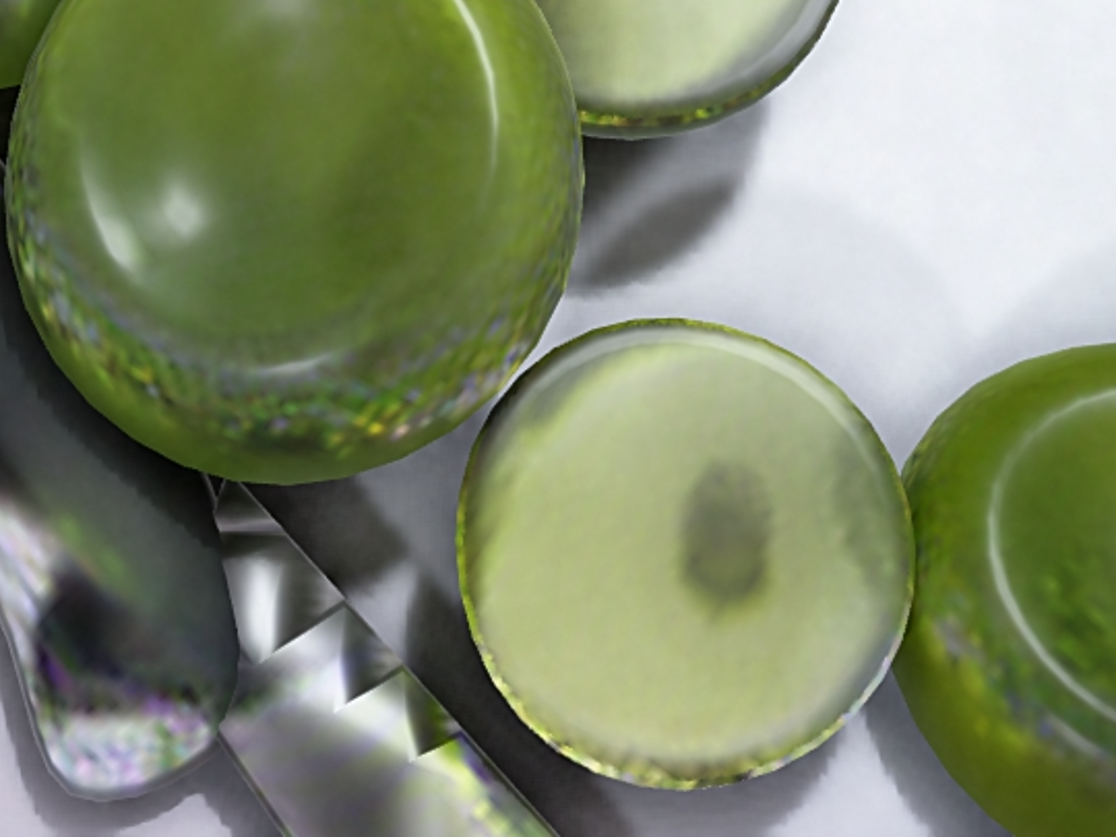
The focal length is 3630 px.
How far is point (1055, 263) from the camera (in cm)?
34.8
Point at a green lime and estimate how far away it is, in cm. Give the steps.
Pixel: (294, 234)
Edges: (35, 51), (553, 310)
Size in pixels = sqrt((553 - 35)^2 + (310 - 51)^2) = 579 px
Physical size: about 5.2 cm
Distance from the camera = focal length * physical size / size in pixels = 3630 * 5.2 / 579 = 32.6 cm
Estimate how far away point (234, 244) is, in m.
0.322
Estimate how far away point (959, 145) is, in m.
0.352
